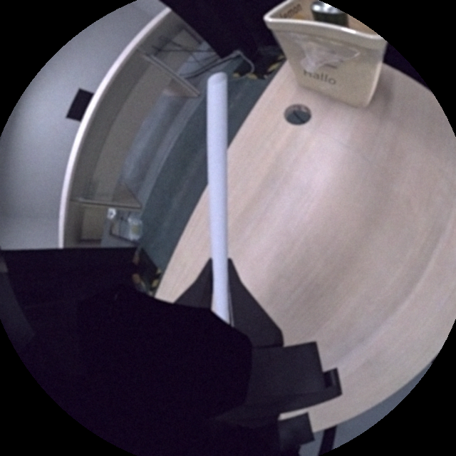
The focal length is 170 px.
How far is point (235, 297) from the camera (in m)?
0.079
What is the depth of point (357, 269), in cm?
18.5
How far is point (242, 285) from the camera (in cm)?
9.0
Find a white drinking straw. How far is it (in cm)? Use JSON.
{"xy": [219, 261], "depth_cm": 11.9}
